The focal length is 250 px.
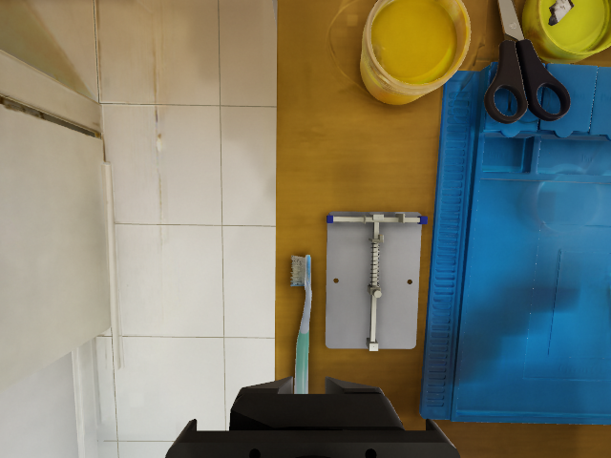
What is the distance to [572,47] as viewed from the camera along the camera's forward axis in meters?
0.20

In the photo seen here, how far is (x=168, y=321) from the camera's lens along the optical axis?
972mm

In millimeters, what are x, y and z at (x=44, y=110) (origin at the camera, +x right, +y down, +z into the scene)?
(-745, -339, 714)

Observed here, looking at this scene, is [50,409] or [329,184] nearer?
[329,184]

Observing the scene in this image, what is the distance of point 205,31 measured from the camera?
88.7 centimetres

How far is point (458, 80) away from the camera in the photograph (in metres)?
0.20

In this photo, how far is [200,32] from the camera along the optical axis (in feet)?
2.91

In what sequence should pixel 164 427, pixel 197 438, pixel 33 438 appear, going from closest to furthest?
pixel 197 438
pixel 33 438
pixel 164 427

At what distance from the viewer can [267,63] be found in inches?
35.36

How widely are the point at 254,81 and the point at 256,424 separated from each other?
1.02 m

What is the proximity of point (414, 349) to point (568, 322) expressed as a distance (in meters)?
0.14

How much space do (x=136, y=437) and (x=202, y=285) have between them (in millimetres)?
687

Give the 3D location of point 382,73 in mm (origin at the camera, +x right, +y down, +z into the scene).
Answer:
(51, -104, 167)

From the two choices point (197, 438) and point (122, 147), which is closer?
point (197, 438)

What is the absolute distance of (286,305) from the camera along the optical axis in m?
0.22

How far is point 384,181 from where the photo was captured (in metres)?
0.21

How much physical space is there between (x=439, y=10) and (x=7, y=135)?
940 mm
